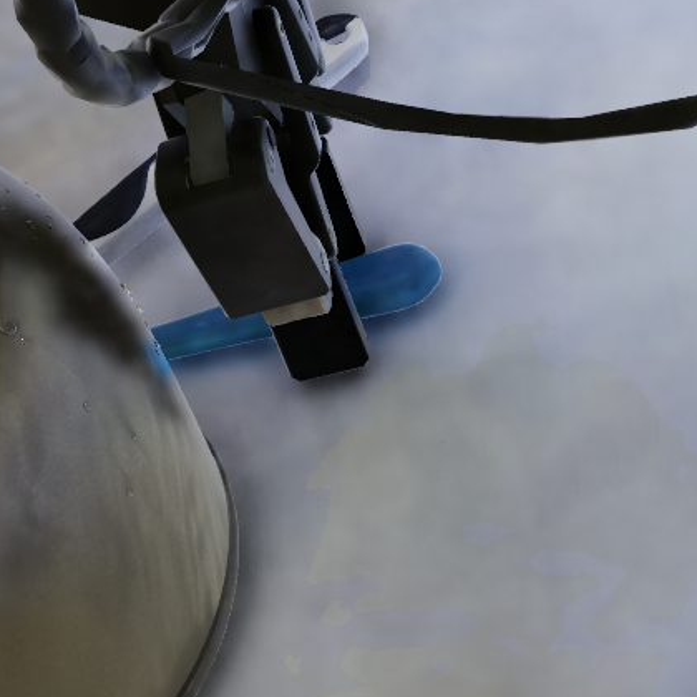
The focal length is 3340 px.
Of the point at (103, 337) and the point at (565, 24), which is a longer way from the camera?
The point at (565, 24), it's more distant.
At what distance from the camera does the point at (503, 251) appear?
Roughly 34.9 in.
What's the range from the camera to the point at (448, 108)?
Somewhere near 37.1 in.
